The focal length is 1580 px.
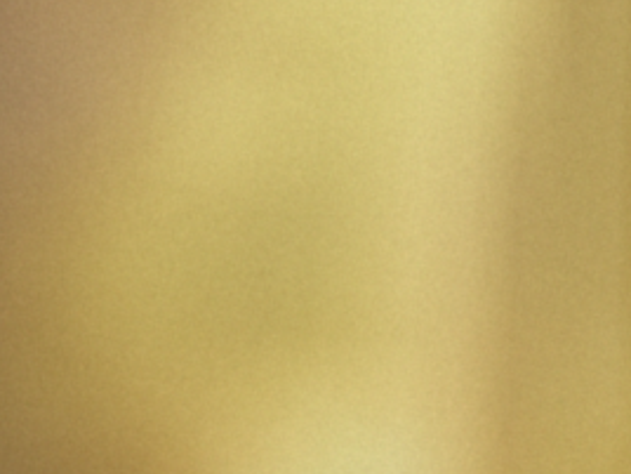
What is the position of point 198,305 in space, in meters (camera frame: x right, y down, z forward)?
(-0.010, 0.006, 0.134)

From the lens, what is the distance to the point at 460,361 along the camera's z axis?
129mm

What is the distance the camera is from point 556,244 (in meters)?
0.131

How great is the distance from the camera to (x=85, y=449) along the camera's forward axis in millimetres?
131

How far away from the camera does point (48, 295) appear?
0.136 meters

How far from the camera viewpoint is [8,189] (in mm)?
140

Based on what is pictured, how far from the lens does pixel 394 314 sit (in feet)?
0.430

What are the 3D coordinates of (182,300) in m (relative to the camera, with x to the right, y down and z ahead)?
(-0.011, 0.005, 0.134)

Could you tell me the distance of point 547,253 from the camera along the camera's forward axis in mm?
131

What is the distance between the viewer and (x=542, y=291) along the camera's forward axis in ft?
0.426

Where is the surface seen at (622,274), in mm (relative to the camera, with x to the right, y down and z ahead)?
(25, 3, 130)

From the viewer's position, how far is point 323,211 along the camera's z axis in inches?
5.32
